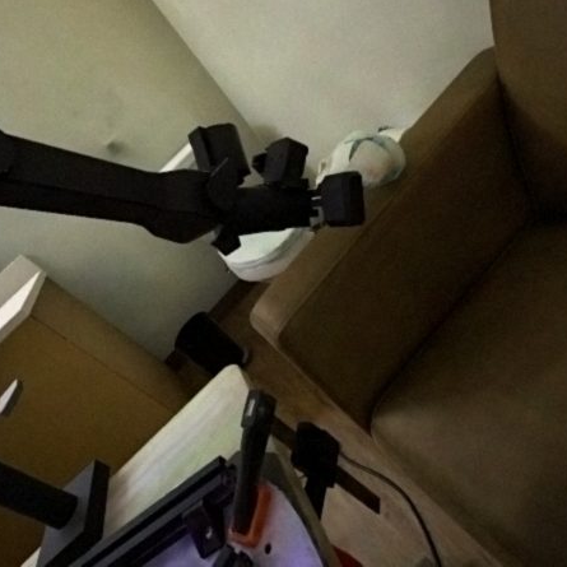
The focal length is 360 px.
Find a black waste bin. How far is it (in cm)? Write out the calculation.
Pixel: (204, 335)
Endpoints: (198, 365), (225, 332)
Apparent span = √((225 − 198)² + (365 − 332)²) = 43 px
True span ≈ 18.0 cm
Distance = focal length × true span / apparent span = 360 × 18.0 / 43 = 150.7 cm
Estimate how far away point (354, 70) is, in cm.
106.8
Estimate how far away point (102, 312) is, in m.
1.73
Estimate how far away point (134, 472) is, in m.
0.42
